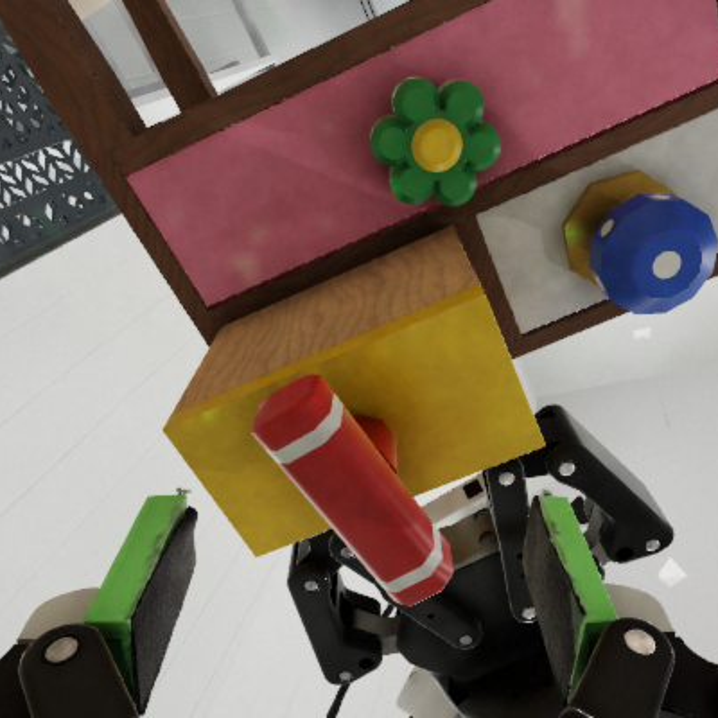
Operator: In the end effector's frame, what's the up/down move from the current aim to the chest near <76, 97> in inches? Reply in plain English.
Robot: Offset is 3.5 in up.
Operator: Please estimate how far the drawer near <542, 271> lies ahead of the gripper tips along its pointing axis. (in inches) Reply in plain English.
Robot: Roughly 3.8 in ahead of the tips.
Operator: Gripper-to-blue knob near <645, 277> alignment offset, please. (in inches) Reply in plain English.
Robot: You'd go 3.5 in to the right and 1.5 in up.
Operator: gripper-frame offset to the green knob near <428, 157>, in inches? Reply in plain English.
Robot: The fingertips will meet the green knob near <428, 157> after a gripper-frame move of 0.8 in to the right, 2.9 in up and 2.5 in forward.
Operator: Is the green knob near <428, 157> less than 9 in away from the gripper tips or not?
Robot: Yes
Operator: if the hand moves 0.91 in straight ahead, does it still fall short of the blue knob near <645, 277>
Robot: Yes
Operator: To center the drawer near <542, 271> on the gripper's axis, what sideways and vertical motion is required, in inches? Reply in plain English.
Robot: To center the drawer near <542, 271> on the tool axis, the gripper moves 2.6 in to the right and 1.1 in up.
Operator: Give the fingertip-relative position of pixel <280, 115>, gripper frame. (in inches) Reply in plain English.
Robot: To get to pixel <280, 115>: 1.1 in to the left, 3.3 in up and 3.8 in forward.
